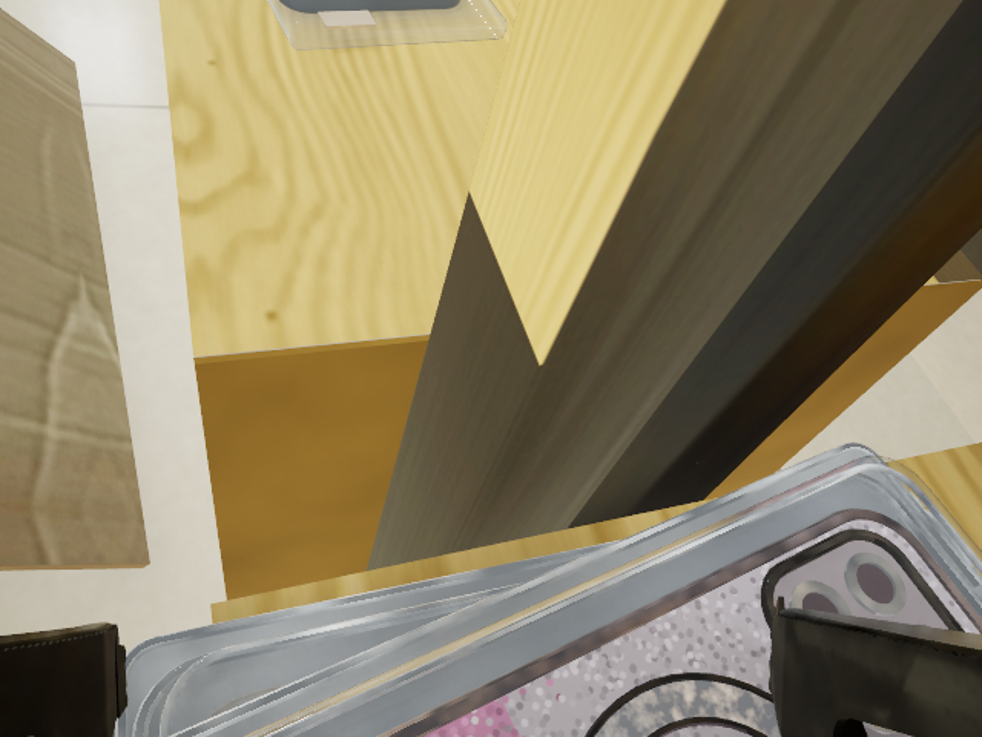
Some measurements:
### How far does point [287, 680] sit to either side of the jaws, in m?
From here, 0.031 m to the left.

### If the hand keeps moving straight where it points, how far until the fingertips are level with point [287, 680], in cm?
It's 2.8 cm.

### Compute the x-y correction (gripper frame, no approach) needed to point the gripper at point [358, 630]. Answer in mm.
Move 19 mm to the left and 13 mm down.

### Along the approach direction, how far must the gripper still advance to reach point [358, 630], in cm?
3.5 cm from the fingertips.

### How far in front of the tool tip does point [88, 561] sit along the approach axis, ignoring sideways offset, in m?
Roughly 0.185 m.

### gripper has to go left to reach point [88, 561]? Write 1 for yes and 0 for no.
1

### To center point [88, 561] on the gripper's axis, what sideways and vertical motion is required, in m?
To line the gripper up with point [88, 561] in its own frame, it should move 0.153 m to the left and 0.057 m down.

